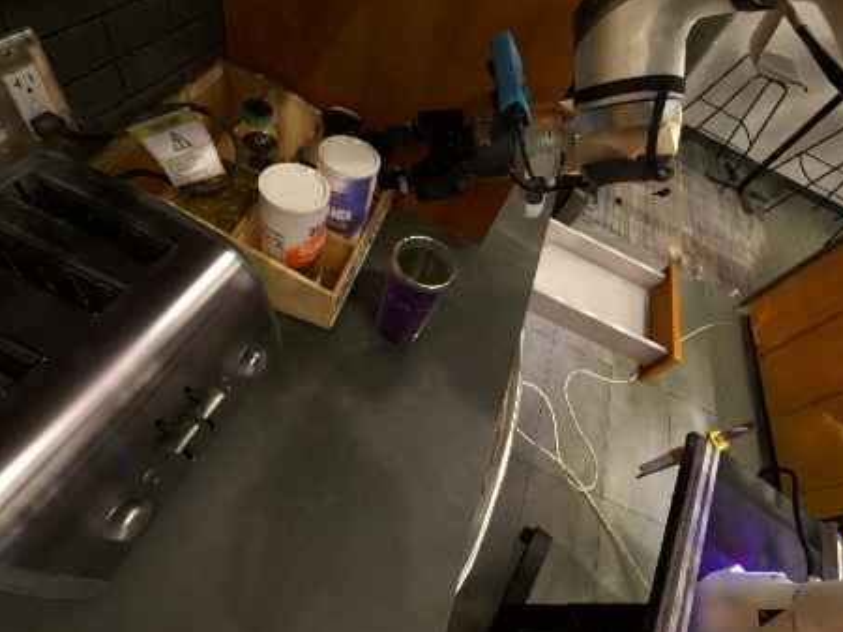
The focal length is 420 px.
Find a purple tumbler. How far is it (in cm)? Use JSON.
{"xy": [424, 280], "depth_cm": 59.9}
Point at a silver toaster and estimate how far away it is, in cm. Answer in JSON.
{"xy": [27, 421], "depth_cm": 27.4}
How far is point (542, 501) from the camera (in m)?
1.48
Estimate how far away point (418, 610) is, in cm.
46.4
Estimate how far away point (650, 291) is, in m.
1.08
